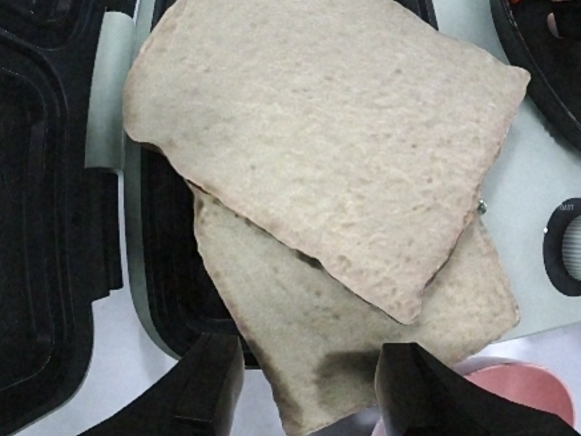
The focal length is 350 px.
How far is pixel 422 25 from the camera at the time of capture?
110 millimetres

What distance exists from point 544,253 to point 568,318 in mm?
40

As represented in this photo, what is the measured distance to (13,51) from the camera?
86 millimetres

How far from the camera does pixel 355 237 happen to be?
10.6 centimetres

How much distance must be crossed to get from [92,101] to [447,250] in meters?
0.15

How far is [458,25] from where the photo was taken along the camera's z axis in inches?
5.53

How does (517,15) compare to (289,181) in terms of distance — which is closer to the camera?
(289,181)

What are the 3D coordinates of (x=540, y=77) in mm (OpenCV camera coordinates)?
(107, -64, 118)

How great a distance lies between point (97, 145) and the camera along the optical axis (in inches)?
5.09

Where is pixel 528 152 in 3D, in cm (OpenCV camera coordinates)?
(11.1, -3.3, 13.7)

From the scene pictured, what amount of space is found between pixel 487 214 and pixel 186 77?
133 mm

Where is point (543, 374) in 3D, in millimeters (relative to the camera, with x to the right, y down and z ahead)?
(134, 83, 140)

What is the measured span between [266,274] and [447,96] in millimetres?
90

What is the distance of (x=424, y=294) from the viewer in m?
0.12

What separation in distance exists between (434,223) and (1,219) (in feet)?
0.46

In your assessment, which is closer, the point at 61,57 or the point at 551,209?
the point at 61,57

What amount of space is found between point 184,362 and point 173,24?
0.12 meters

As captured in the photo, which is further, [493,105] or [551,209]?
[551,209]

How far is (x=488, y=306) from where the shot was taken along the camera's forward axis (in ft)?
0.38

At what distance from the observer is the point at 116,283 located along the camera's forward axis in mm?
135

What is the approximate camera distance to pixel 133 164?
14.5 centimetres
